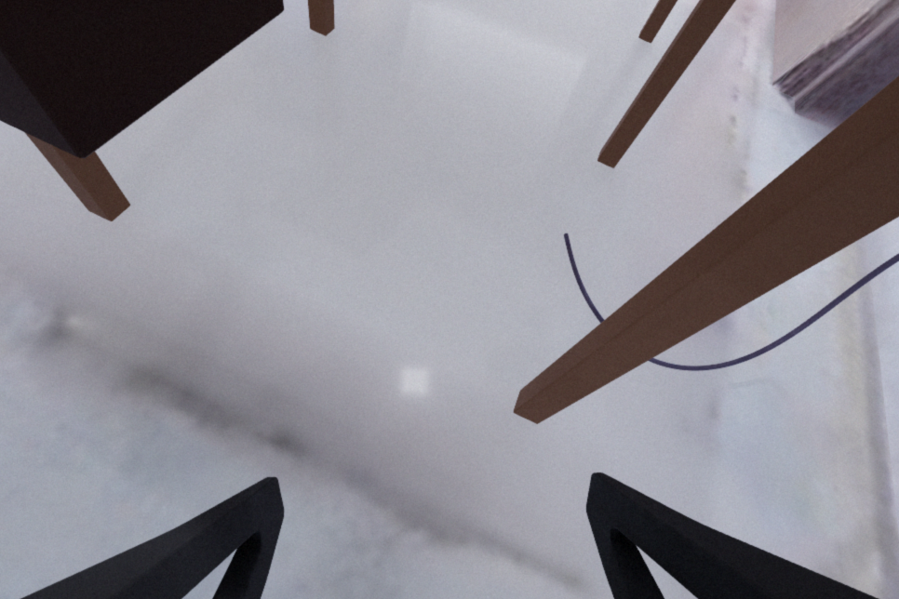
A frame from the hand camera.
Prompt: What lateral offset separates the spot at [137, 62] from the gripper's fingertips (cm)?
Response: Measured sideways from the fingers, the position of the spot at [137, 62] is 22.1 centimetres to the left.

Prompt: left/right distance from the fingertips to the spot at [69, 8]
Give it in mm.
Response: For the fingers to line up with the spot at [69, 8], the hand should shift 224 millimetres to the left.

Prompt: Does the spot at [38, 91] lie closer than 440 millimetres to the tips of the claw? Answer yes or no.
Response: Yes

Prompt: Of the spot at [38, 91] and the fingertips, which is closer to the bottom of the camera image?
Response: The fingertips are nearer the bottom of the camera image than the spot at [38, 91].

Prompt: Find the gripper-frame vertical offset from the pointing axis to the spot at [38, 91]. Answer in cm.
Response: In the gripper's frame, the vertical correction needed to align with the spot at [38, 91] is 14.2 centimetres up.

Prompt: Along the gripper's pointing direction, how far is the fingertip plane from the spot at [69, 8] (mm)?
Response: Ignoring sideways offset, the spot at [69, 8] is ahead of the fingertips along the gripper's pointing direction by 209 millimetres.

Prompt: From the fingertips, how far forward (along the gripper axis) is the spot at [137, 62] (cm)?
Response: Along the gripper's pointing direction, the spot at [137, 62] lies ahead of the fingertips by 25.8 centimetres.

